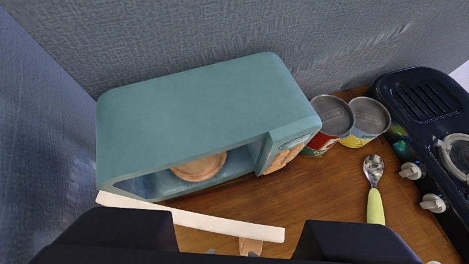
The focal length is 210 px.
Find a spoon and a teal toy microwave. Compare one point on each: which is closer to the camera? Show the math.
Spoon: at (373, 161), depth ~ 34.3 cm
Teal toy microwave: at (248, 88), depth ~ 22.1 cm
Compare the depths: 22.1 < 34.3
Closer: teal toy microwave
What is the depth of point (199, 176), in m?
0.291
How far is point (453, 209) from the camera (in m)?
0.283
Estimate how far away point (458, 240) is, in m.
0.285
